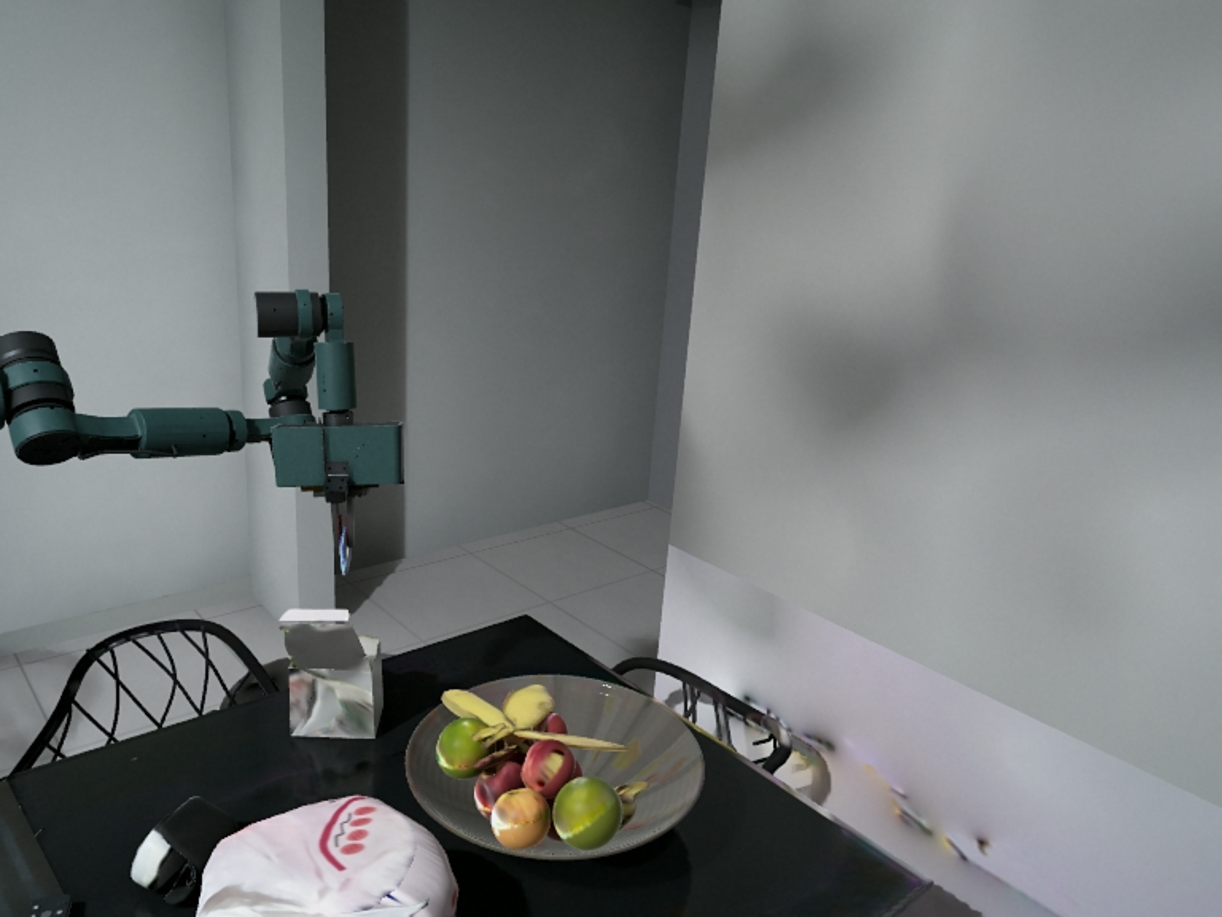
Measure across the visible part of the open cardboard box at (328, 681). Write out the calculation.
Real span ≈ 12.1 cm
Opposite edges: (289, 682), (381, 680)
Apparent span = √((381 − 289)² + (682 − 680)²) = 92 px
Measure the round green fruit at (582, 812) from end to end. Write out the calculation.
Real span ≈ 7.6 cm
Opposite edges: (552, 812), (622, 812)
Apparent span = 622 − 552 = 70 px
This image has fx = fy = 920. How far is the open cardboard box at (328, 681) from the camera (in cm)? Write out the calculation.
Depth = focal length × real span / apparent span = 920 × 12.1 / 92 = 121.0 cm
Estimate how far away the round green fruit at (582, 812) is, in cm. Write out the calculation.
Depth = focal length × real span / apparent span = 920 × 7.6 / 70 = 99.9 cm
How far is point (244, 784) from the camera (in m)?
1.14
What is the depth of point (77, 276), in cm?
261.0
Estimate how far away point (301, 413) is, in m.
1.34
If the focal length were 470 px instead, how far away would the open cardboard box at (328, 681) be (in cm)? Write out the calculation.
Depth = focal length × real span / apparent span = 470 × 12.1 / 92 = 61.8 cm
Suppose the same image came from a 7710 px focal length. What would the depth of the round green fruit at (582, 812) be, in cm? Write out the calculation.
Depth = focal length × real span / apparent span = 7710 × 7.6 / 70 = 837.1 cm
